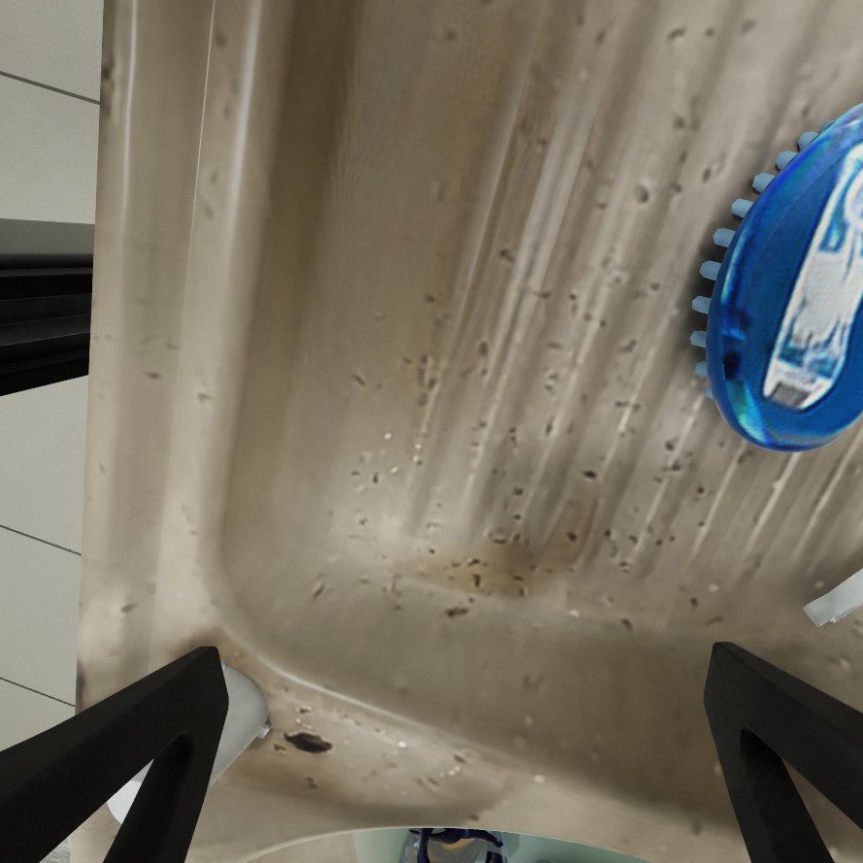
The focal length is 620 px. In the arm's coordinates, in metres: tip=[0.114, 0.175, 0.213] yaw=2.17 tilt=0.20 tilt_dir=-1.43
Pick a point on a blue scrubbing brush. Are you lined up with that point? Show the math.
Blue scrubbing brush: pixel (796, 383)
Going straight down, the gripper lands at: (530, 441)
Gap right in the picture ≈ 0.090 m
Gap up in the picture ≈ 0.029 m
Picture right, in the arm's axes = (cos(yaw), sin(yaw)) = (cos(2.17), sin(2.17)) = (-0.564, 0.826)
Picture up, in the arm's axes = (-sin(yaw), cos(yaw)) = (-0.826, -0.564)
Move = gap right × picture right + gap up × picture up = 0.090 × (-0.564, 0.826) + 0.029 × (-0.826, -0.564) = (-0.075, 0.058) m
New position = tip + move = (0.114, 0.175) + (-0.075, 0.058) = (0.039, 0.233) m
Distance to move = √((-0.075)² + 0.058²) = 0.095 m
Lined up (within 0.02 m)? 0.095 ≥ 0.02, so no
